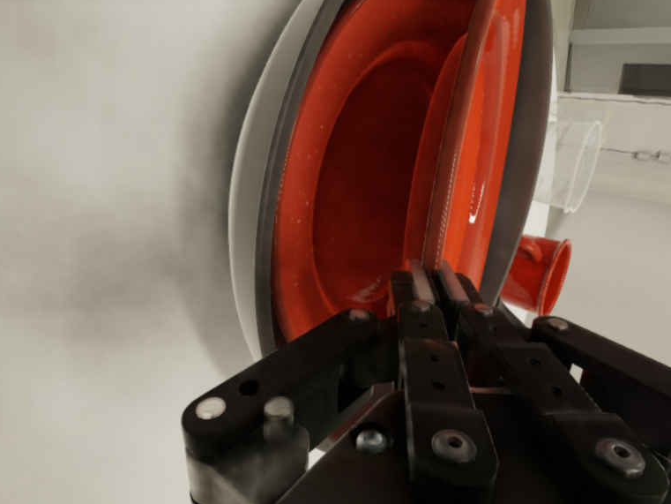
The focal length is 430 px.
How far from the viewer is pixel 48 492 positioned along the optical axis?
6.78 inches

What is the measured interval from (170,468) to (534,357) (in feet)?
0.649

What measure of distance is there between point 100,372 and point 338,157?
0.508 feet

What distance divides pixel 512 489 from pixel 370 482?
0.92 inches

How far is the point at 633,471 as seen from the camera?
6.4 cm

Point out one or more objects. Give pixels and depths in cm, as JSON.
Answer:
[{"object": "black frying pan", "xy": [272, 101], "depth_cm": 14.4}, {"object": "red plate", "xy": [472, 184], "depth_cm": 34.1}]

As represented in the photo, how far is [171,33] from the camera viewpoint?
160 millimetres

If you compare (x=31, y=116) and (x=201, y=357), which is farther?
(x=201, y=357)

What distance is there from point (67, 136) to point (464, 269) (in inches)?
11.34

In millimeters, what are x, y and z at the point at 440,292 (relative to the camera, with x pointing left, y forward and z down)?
(-35, 142, 13)

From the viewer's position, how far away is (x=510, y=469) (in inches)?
2.95

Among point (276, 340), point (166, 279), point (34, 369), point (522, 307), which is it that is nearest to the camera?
point (34, 369)

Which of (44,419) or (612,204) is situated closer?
(44,419)

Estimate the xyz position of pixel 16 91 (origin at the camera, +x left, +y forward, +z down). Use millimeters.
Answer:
(96, 129, -48)

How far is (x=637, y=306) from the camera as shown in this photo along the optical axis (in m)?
1.189

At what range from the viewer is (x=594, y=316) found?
1200mm

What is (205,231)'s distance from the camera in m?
0.196

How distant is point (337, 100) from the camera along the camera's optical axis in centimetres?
20.2
